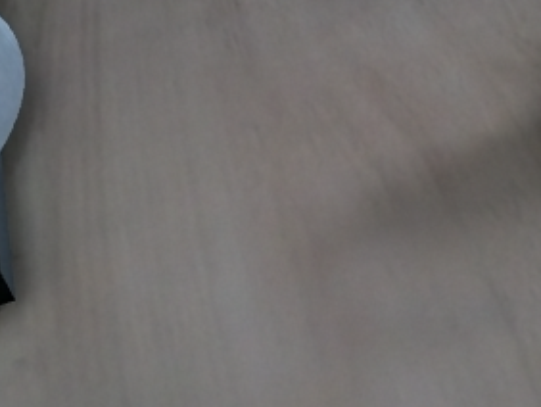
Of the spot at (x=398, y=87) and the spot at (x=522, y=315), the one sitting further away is the spot at (x=398, y=87).
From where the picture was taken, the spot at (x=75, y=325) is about 12.4 inches away.
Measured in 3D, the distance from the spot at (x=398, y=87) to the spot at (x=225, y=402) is 4.3 inches.
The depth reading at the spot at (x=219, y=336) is 11.9 inches.
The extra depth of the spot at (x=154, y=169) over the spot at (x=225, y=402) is 2.3 inches.
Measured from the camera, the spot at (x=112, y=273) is 12.8 inches away.
